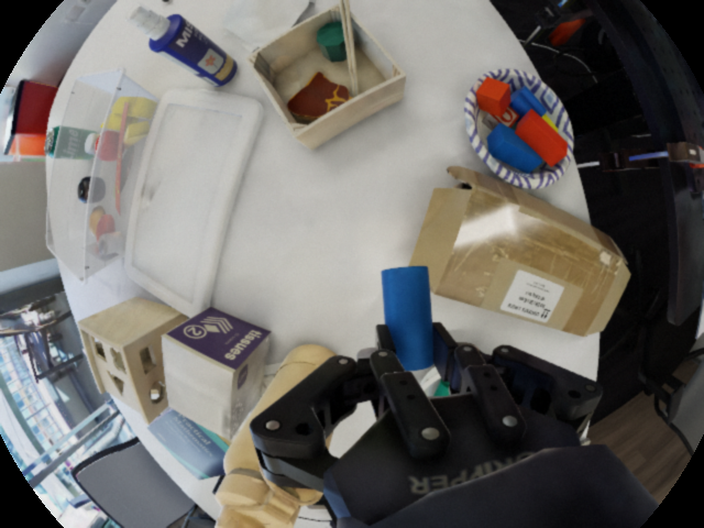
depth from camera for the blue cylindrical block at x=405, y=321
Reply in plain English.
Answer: The blue cylindrical block at x=405, y=321 appears at a camera distance of 149 mm.
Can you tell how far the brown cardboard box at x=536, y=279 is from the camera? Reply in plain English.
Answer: The scene depth at the brown cardboard box at x=536, y=279 is 251 mm.
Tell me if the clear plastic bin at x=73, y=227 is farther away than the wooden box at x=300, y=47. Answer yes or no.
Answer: yes
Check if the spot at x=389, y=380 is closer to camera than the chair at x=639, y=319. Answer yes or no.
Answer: yes
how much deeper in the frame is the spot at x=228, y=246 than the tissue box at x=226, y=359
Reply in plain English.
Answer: The distance from the camera to the spot at x=228, y=246 exceeds that to the tissue box at x=226, y=359 by 76 mm.
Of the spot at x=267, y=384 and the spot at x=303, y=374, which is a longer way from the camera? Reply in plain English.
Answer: Between the spot at x=267, y=384 and the spot at x=303, y=374, the greater distance from the camera belongs to the spot at x=267, y=384.
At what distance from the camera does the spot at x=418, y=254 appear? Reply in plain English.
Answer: The camera sees the spot at x=418, y=254 at a depth of 274 mm.
